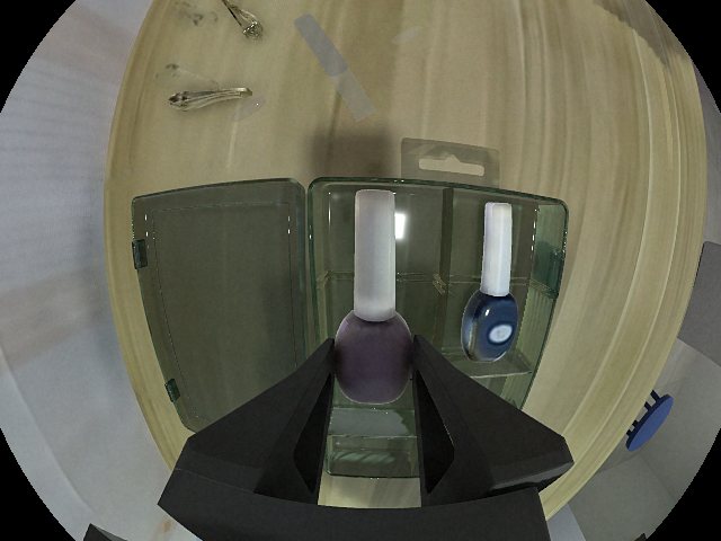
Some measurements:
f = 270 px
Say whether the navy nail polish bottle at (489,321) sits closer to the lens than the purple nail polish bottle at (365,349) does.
no
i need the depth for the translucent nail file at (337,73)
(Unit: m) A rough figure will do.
It's 0.12 m away.
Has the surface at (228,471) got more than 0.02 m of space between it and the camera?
yes
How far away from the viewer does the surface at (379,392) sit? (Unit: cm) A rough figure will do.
Looks like 10 cm.
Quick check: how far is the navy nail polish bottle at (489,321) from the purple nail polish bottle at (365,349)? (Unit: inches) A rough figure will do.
Looks like 3 in.
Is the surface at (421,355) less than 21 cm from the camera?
yes
